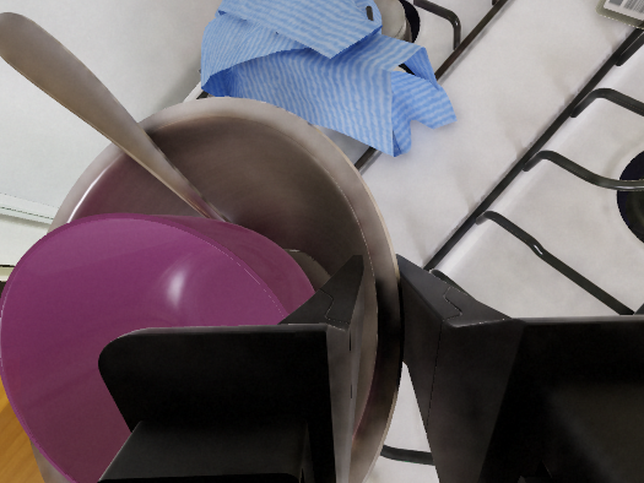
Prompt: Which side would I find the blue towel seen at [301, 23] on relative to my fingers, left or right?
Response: Should be left.

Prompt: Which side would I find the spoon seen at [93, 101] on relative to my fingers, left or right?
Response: Should be left.

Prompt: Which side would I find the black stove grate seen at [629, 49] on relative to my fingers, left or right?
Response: Should be right.

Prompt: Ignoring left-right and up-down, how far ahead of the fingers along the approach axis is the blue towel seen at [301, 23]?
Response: The blue towel seen at [301, 23] is 14.0 cm ahead.

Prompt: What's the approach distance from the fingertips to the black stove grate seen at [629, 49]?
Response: The black stove grate seen at [629, 49] is 15.0 cm ahead.

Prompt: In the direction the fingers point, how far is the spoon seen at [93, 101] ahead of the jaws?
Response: Still 3.4 cm.

